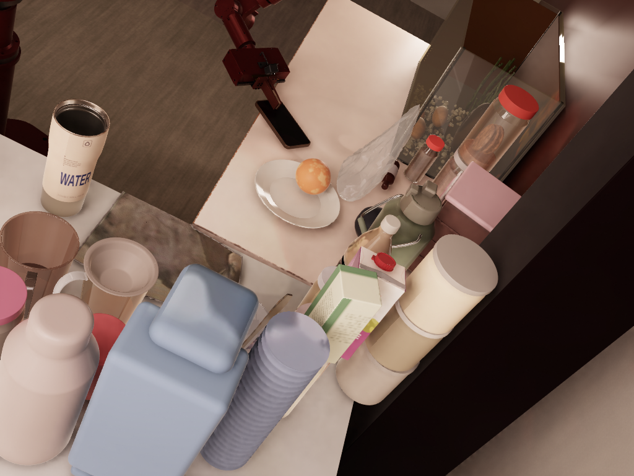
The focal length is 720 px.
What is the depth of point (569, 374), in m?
1.100
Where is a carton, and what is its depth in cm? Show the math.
Location: (349, 290)
Edges: (320, 291), (364, 327)
Span in pixels = √((364 − 320)² + (327 − 291)²) = 57 px
True span ≈ 7.9 cm
Depth = focal length × true span ÷ span in pixels = 720 × 7.9 ÷ 57 = 99.8 cm
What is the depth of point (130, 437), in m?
0.869
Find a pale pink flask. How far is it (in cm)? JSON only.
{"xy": [48, 363], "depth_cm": 80.8}
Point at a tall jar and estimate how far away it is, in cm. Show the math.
Location: (492, 125)
Edges: (474, 125), (507, 149)
Span in pixels = √((507 − 474)² + (149 − 125)²) = 41 px
True span ≈ 8.9 cm
Depth = focal length × true span ÷ span in pixels = 720 × 8.9 ÷ 41 = 156.3 cm
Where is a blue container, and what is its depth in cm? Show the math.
Location: (181, 361)
Edges: (107, 357), (228, 407)
Span in pixels = √((228 − 107)² + (407 − 357)²) = 131 px
True span ≈ 14.2 cm
Depth = focal length × true span ÷ span in pixels = 720 × 14.2 ÷ 131 = 78.0 cm
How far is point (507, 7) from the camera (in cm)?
198.1
